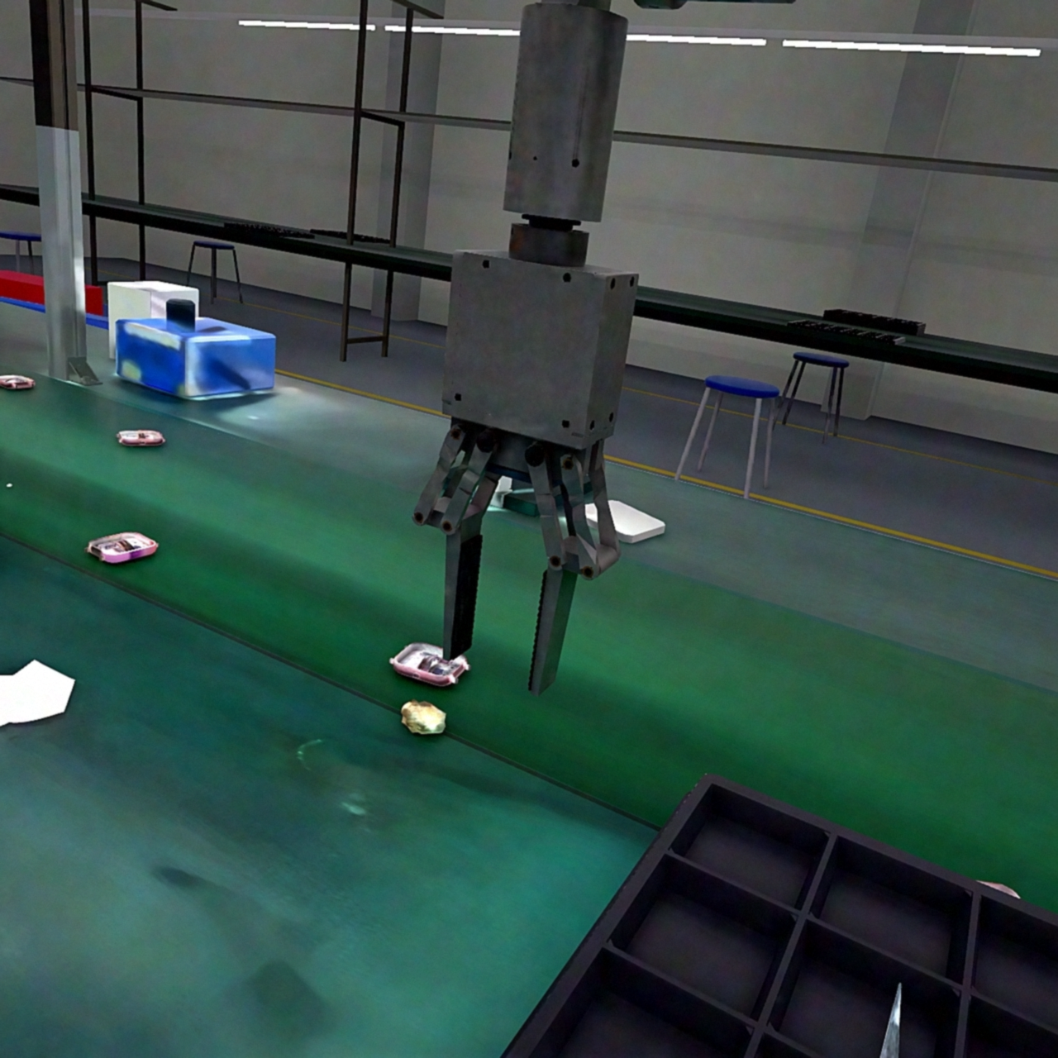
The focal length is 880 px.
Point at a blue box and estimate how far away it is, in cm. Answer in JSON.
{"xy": [141, 351], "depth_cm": 130.8}
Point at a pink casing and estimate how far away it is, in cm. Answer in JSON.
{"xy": [429, 661], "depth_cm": 62.3}
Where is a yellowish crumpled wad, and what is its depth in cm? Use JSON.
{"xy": [424, 713], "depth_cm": 55.5}
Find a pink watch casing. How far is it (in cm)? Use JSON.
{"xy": [113, 545], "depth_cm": 75.1}
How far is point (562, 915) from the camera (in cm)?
42.6
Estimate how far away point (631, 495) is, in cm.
111.2
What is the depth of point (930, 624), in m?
0.837
